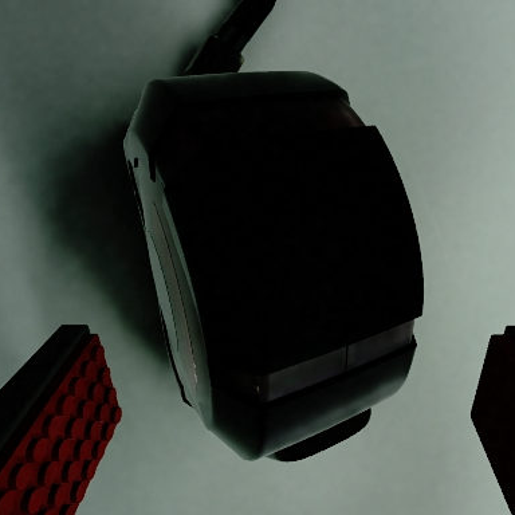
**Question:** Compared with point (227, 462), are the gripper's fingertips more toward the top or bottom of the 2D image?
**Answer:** top

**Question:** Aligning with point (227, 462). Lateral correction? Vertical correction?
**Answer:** left 2.9 centimetres, down 9.0 centimetres

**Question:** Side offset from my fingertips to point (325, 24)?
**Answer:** right 0.8 centimetres

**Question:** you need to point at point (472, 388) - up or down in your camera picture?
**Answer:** down

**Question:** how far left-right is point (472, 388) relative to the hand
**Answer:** right 9.1 centimetres

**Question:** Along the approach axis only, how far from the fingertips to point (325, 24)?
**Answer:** ~9.8 centimetres

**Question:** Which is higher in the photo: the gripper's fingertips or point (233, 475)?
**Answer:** the gripper's fingertips

